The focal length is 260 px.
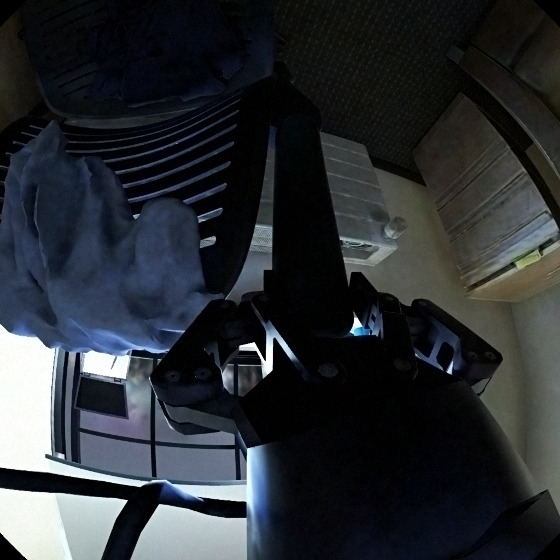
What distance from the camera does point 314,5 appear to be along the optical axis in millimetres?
460

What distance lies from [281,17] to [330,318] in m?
0.893

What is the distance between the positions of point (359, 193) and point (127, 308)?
0.673 m

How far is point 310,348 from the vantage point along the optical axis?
8.4cm

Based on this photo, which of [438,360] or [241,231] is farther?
[241,231]

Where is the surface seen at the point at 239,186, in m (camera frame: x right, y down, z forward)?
(-0.037, -0.086, 0.226)

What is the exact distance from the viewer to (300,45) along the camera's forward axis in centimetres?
59.8

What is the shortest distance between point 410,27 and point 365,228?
0.734 m

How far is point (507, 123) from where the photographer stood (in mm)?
722

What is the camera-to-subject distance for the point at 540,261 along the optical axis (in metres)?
0.467

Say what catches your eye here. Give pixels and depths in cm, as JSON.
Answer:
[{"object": "radiator thermostat", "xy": [394, 228], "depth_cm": 60.3}, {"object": "wooden cabinet", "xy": [486, 167], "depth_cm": 59.8}, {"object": "dark cloth", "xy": [140, 55], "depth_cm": 24.2}, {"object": "blue grey cloth", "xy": [99, 271], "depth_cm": 21.2}]

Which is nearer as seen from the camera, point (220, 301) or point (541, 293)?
point (220, 301)

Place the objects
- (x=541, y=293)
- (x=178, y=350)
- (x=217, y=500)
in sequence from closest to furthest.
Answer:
(x=217, y=500), (x=178, y=350), (x=541, y=293)

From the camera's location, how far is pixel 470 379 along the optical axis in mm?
82

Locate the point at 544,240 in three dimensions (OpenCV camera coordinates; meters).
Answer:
(0.692, -0.104, 0.421)

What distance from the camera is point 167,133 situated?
305 millimetres

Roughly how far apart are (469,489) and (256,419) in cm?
5.5

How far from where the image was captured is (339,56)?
0.629 meters
